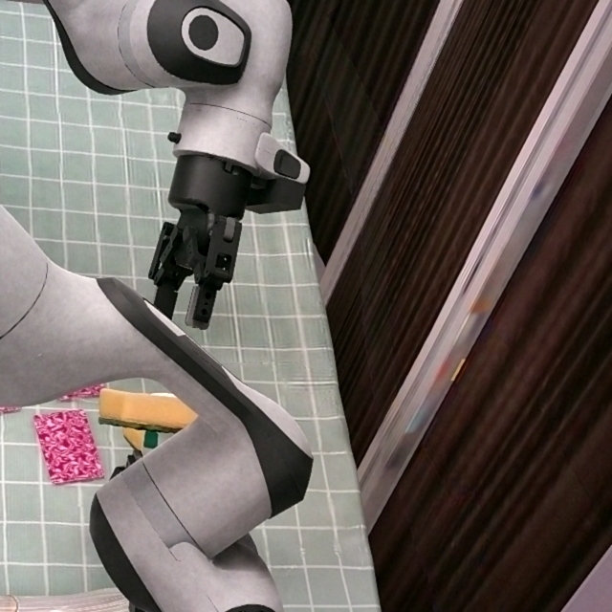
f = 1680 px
Camera distance of the playing card @ (71, 443)? (in m) Answer in JSON.
Answer:
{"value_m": 1.76}
Quick one: is the playing card @ (71, 443) under 0.1 m wide? Answer in JSON.
Answer:
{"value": true}
